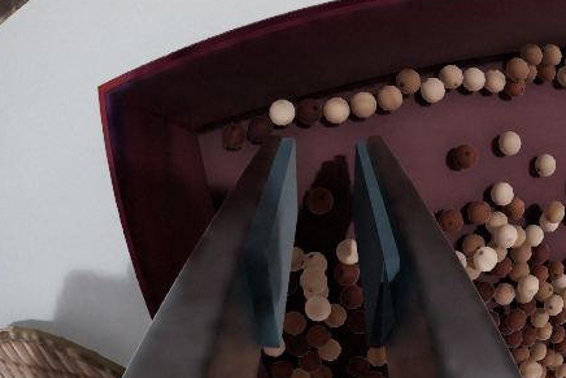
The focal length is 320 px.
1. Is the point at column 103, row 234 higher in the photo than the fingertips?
no
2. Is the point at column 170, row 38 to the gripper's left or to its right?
left
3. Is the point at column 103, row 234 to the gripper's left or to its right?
left
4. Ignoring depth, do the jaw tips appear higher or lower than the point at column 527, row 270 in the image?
higher
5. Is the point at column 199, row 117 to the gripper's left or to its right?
left
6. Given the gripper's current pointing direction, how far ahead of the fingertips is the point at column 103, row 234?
0.3 inches
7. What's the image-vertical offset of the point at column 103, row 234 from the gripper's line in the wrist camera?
down 1.2 inches
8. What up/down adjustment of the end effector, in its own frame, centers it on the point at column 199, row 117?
up 0.5 inches
